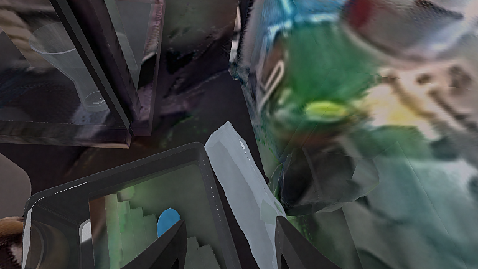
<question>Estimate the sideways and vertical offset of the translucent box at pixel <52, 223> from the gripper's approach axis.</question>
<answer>left 13.8 centimeters / down 5.1 centimeters</answer>
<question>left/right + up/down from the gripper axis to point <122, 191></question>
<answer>left 9.6 centimeters / down 4.2 centimeters</answer>
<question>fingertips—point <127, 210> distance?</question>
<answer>12.4 centimeters</answer>
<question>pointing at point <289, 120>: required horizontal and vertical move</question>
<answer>right 4.0 centimeters / up 2.5 centimeters</answer>
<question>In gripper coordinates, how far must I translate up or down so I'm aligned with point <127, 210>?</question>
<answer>down 4.9 centimeters</answer>
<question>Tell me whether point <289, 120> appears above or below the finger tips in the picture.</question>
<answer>above</answer>
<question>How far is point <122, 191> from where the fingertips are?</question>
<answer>13.7 centimeters</answer>
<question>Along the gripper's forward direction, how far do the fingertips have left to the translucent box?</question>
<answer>6.1 centimeters</answer>
